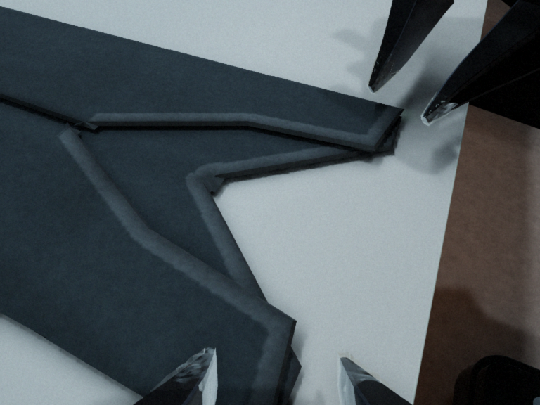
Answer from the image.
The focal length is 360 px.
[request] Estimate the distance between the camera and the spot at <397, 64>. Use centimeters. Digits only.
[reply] 18.7
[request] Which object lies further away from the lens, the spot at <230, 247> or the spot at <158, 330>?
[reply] spot at <230, 247>
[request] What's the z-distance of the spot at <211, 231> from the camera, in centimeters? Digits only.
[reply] 14.6
